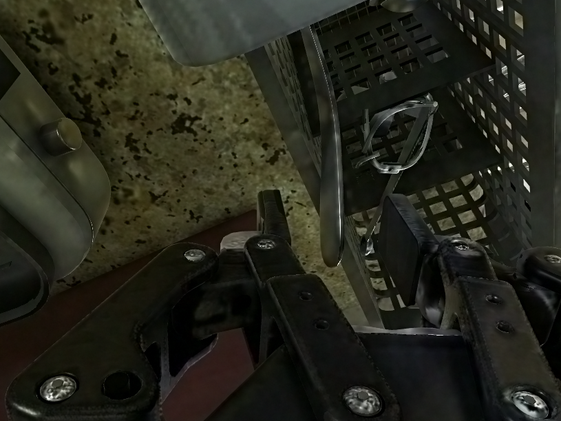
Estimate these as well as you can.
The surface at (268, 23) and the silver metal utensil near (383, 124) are 19 cm apart.
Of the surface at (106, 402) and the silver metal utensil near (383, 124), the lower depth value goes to the surface at (106, 402).
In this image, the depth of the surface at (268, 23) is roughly 6 cm.
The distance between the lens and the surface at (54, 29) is 28 cm.
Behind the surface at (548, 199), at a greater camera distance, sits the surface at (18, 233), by 5 cm.
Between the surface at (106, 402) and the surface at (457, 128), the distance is 25 cm.
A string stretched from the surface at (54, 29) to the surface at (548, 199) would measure 27 cm.
